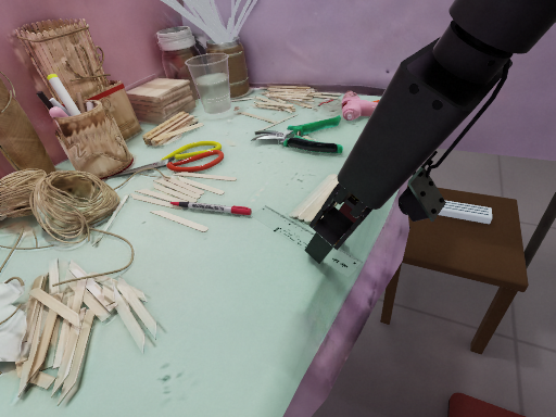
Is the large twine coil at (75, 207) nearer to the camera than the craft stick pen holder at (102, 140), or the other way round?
The large twine coil, I think.
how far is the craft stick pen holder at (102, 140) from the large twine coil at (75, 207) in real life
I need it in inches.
Roughly 5.9 in.
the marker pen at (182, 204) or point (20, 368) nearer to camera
Pretty sure it's point (20, 368).
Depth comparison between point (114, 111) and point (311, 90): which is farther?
Point (311, 90), I'd say.
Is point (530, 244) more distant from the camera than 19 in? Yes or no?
Yes
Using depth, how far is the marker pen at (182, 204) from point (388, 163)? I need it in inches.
That's roughly 13.1 in.
